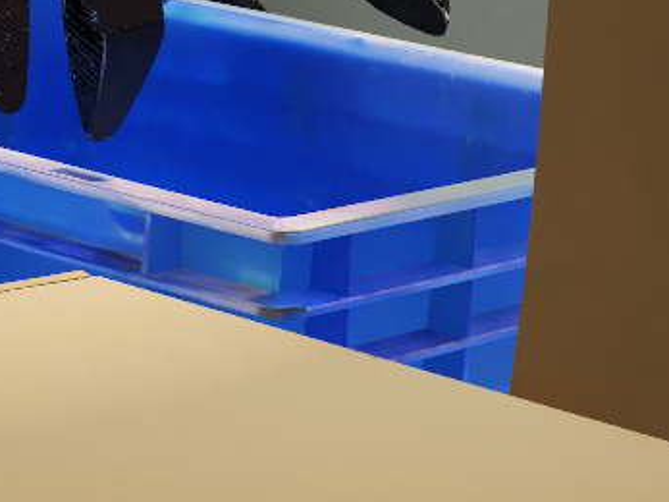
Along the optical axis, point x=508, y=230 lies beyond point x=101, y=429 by 38.9 centimeters.
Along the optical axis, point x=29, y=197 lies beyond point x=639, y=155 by 23.2 centimeters.
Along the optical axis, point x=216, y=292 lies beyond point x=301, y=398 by 25.9 centimeters.
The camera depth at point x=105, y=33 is 129.8 centimeters.
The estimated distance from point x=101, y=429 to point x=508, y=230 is 40.7 centimeters.
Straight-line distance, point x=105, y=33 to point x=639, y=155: 39.5 centimeters.
